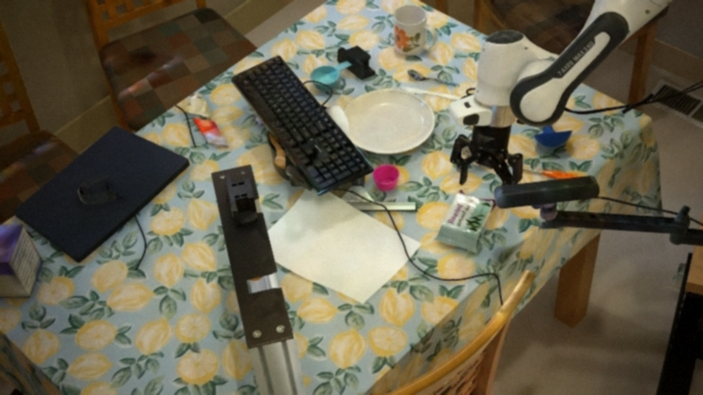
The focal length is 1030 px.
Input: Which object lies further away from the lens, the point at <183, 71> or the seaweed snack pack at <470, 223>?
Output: the point at <183, 71>
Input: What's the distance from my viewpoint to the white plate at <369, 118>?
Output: approx. 8.0 feet
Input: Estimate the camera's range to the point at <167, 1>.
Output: approx. 10.7 feet
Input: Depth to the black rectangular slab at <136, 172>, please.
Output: approx. 7.7 feet
